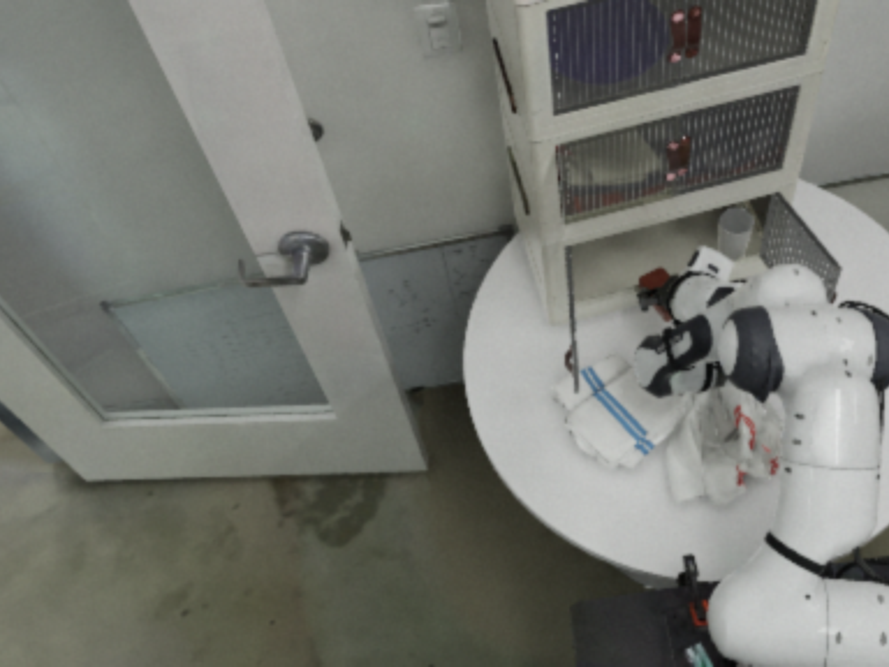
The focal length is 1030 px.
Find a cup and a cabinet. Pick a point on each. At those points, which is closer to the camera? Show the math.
Cup: at (735, 237), depth ≈ 196.0 cm
Cabinet: at (635, 188), depth ≈ 172.5 cm
Compare the depths: 172.5 < 196.0
Answer: cabinet
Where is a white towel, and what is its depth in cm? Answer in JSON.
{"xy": [628, 424], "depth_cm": 183.3}
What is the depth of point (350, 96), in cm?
194.7
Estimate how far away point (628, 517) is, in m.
1.797
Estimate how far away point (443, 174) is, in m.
2.167
